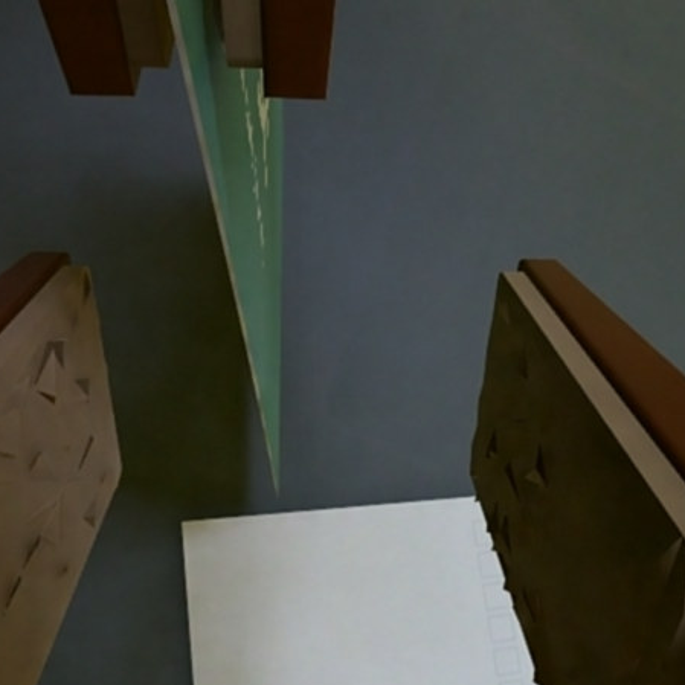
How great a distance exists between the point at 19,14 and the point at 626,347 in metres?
0.21

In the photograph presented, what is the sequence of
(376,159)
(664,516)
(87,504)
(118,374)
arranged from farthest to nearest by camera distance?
(376,159) > (118,374) > (87,504) > (664,516)

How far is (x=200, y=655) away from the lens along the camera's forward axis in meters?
0.16

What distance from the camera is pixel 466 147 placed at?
0.770 ft

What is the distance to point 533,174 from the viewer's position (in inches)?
9.41

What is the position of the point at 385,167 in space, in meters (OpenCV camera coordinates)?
(0.013, -0.051, 0.223)

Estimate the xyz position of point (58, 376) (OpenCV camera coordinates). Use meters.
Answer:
(-0.022, 0.003, 0.055)

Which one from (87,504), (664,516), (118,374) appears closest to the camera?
(664,516)

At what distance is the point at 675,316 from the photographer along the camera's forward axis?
0.24 metres

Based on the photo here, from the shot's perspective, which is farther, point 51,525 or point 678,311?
point 678,311

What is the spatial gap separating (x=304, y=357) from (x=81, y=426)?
134mm

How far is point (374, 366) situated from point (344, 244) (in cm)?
3.7

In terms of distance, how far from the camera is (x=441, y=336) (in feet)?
0.69

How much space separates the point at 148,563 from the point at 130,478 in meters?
0.02

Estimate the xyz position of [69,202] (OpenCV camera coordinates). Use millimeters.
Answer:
(-70, -35, 190)

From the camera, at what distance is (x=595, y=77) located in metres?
0.26

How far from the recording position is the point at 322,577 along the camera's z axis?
17.2cm

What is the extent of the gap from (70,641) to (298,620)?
0.05m

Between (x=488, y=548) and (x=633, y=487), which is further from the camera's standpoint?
(x=488, y=548)

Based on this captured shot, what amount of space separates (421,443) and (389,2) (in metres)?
0.14

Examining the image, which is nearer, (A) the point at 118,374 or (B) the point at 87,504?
(B) the point at 87,504

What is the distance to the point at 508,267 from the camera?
0.22 meters

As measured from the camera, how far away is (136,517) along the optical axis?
0.17m
